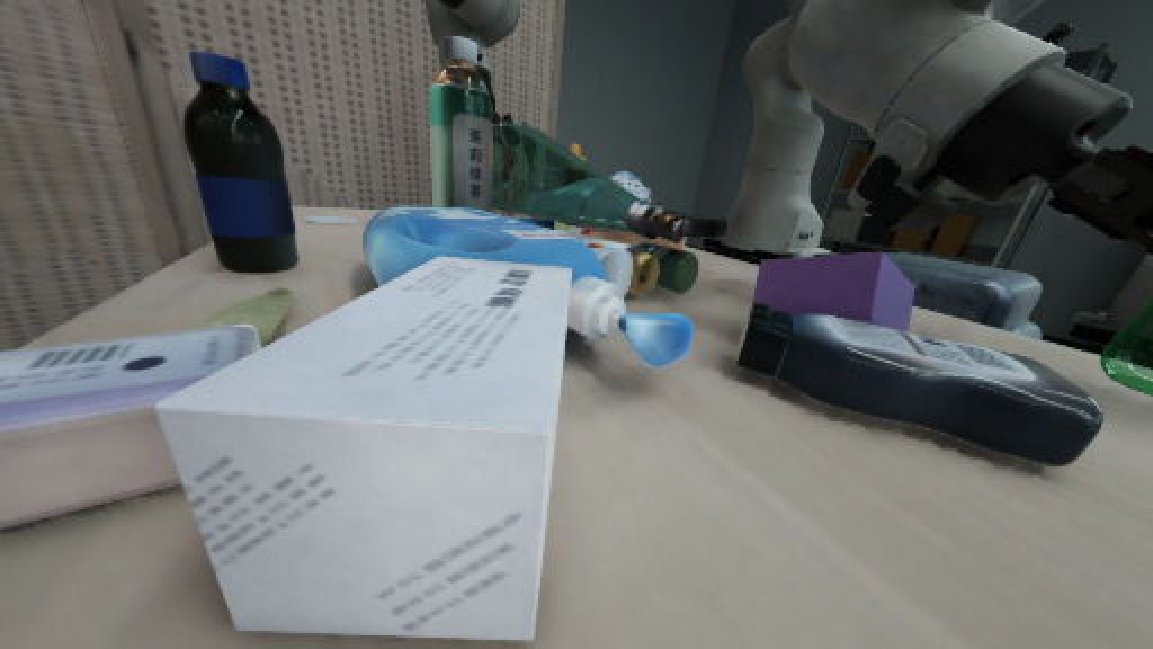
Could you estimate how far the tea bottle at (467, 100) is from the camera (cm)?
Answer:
35.0 centimetres.
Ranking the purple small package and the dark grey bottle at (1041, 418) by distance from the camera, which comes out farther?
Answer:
The purple small package.
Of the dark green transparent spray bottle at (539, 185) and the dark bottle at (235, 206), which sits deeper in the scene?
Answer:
The dark green transparent spray bottle.
